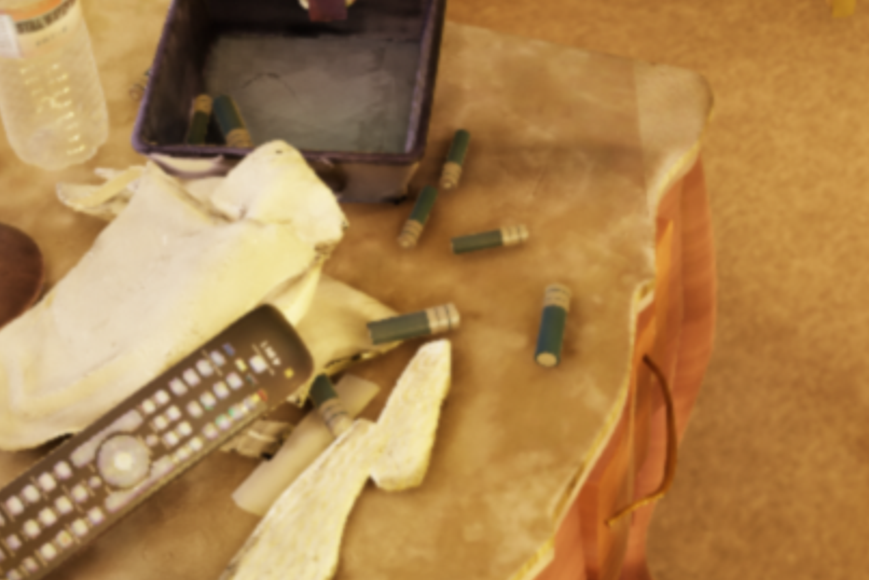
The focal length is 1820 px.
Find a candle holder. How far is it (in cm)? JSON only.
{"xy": [1, 264], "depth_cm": 104.5}
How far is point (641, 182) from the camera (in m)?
1.078
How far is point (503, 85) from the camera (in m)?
1.143
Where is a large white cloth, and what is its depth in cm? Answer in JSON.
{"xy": [177, 285], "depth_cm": 94.7}
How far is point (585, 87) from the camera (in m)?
1.137
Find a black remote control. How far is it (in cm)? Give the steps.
Pixel: (63, 522)
Endpoints: (97, 419), (155, 496)
Span in the image = sqrt((155 - 97)^2 + (496 - 419)^2) = 96 px
Physical span: about 4.9 cm
Depth = focal length * physical span / span in the image = 1820 * 4.9 / 96 = 92.9 cm
